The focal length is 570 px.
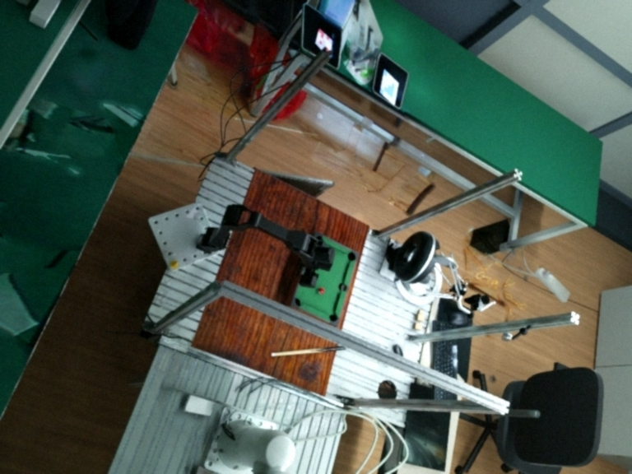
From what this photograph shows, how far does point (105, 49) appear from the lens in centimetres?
228.5

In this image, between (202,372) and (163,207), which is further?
(163,207)

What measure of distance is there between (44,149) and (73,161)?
0.105m

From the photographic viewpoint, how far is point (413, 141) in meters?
3.898

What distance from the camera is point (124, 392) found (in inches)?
105.72

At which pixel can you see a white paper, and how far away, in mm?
(409, 349), 2582 mm

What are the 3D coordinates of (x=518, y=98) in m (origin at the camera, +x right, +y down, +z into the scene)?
(1.203, -0.822, 3.366)

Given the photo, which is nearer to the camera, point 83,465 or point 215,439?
point 215,439

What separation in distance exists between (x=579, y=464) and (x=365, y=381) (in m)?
1.008

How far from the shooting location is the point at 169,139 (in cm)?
310.5

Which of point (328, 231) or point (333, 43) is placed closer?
point (328, 231)

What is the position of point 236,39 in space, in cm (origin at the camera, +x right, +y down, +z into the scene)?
(-48.4, -120.1, 345.9)

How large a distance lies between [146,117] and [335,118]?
1.603m

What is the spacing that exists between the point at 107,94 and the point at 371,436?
2.253 meters

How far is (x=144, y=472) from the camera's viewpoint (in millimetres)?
1911

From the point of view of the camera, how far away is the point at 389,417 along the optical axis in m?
2.464

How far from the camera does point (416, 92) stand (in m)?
3.004

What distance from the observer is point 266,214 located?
2.428 metres
